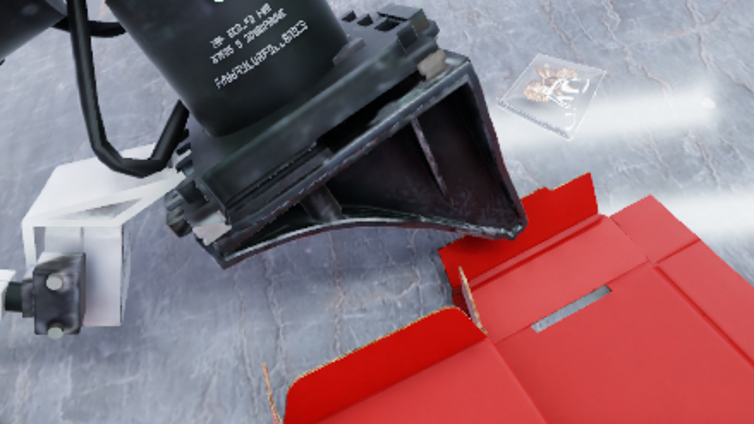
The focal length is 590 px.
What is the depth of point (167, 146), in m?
0.189
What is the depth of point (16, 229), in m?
0.336
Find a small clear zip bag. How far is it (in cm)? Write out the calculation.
Location: (557, 105)
Edges: (522, 74), (589, 107)
Size in the image = √((589 - 522)² + (107 - 74)²) = 75 px
Actual size ≈ 3.9 cm
Depth = focal length · actual size / size in the image = 590 · 3.9 / 75 = 30.7 cm
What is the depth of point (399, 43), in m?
0.168
